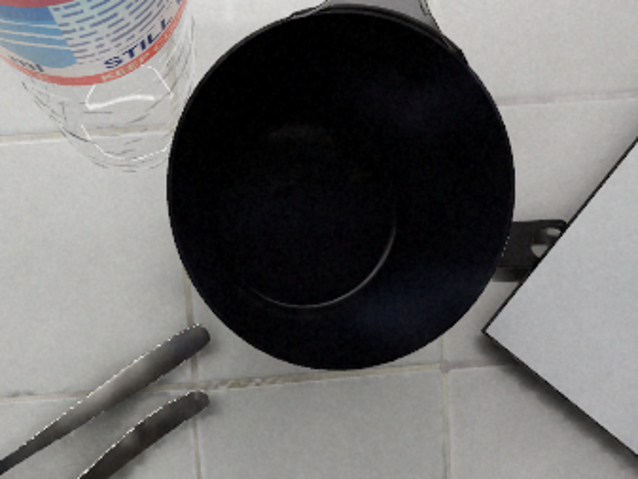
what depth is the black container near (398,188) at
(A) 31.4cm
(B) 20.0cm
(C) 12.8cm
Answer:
B
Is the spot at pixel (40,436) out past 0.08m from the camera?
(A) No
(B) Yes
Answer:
B
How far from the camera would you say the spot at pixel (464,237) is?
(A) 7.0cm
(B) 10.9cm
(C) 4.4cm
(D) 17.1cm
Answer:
D
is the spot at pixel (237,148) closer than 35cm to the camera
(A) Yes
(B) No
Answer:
A
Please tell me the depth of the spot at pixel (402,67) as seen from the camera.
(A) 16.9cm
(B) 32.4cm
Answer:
A
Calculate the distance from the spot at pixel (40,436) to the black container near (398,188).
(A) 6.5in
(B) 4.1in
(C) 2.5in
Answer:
A
